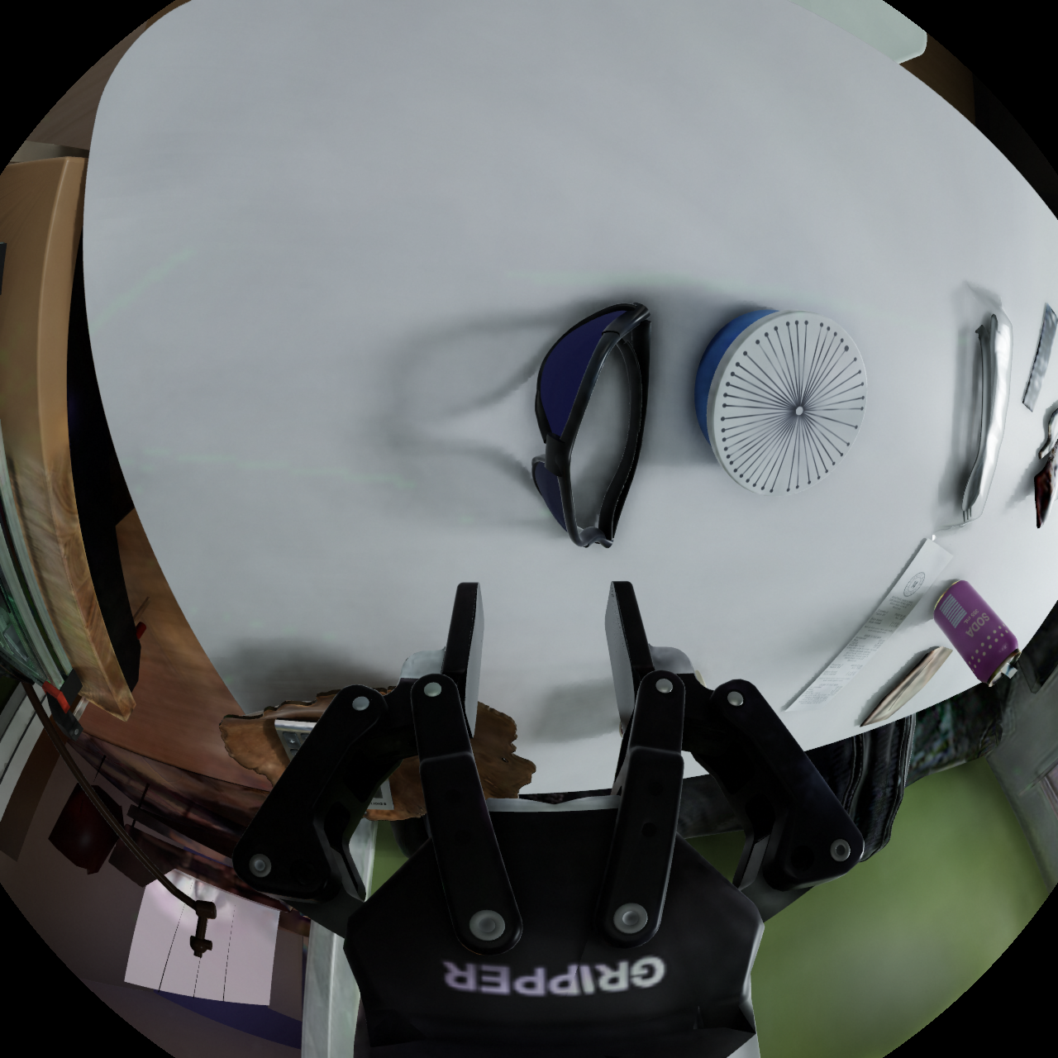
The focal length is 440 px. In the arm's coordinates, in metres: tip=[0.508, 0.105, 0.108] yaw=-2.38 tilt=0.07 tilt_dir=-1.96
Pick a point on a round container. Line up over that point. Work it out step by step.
Round container: at (761, 426)
Spot straight below the gripper: (526, 459)
Offset right in the image ≈ 0.117 m
Offset up in the image ≈ 0.035 m
Image right, in the arm's axes = (cos(yaw), sin(yaw)) = (cos(-2.38), sin(-2.38)) = (-0.724, -0.690)
Image up, in the arm's axes = (-sin(yaw), cos(yaw)) = (0.690, -0.724)
Move = offset right × image right + offset up × image up = 0.117 × (-0.724, -0.690) + 0.035 × (0.690, -0.724) = (-0.061, -0.106) m
Target = tip + move = (0.508, 0.105) + (-0.061, -0.106) = (0.447, -0.001) m
Length of the move = √((-0.061)² + (-0.106)²) = 0.122 m
Lined up already (within 0.02 m)? 0.122 ≥ 0.02, so no
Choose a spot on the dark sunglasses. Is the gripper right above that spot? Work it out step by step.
Dark sunglasses: at (555, 407)
Spot straight below the gripper: (526, 459)
Offset right in the image ≈ 0.012 m
Offset up in the image ≈ 0.038 m
Image right, in the arm's axes = (cos(yaw), sin(yaw)) = (cos(-2.38), sin(-2.38)) = (-0.724, -0.690)
Image up, in the arm's axes = (-sin(yaw), cos(yaw)) = (0.690, -0.724)
Move = offset right × image right + offset up × image up = 0.012 × (-0.724, -0.690) + 0.038 × (0.690, -0.724) = (0.018, -0.036) m
Target = tip + move = (0.508, 0.105) + (0.018, -0.036) = (0.526, 0.069) m
Length of the move = √(0.018² + (-0.036)²) = 0.040 m
Lined up (within 0.02 m)? 0.040 ≥ 0.02, so no
